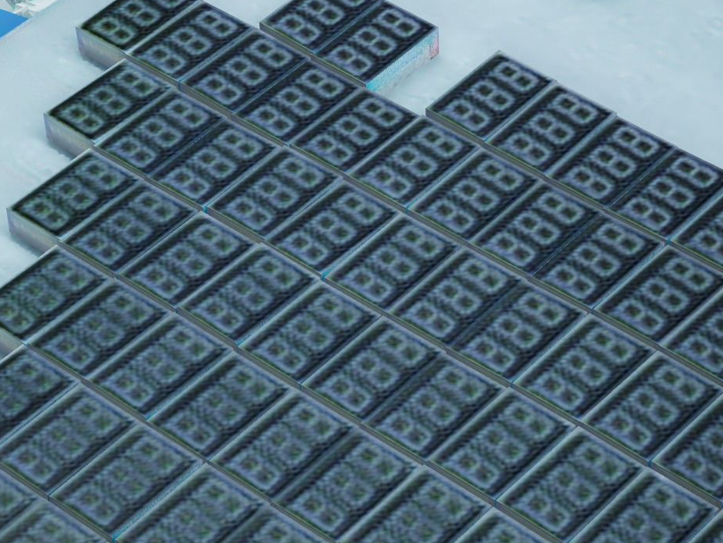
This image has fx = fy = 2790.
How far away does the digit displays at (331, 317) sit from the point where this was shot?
~0.513 meters
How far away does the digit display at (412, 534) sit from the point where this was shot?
~0.474 meters
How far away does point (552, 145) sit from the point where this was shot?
~0.545 meters
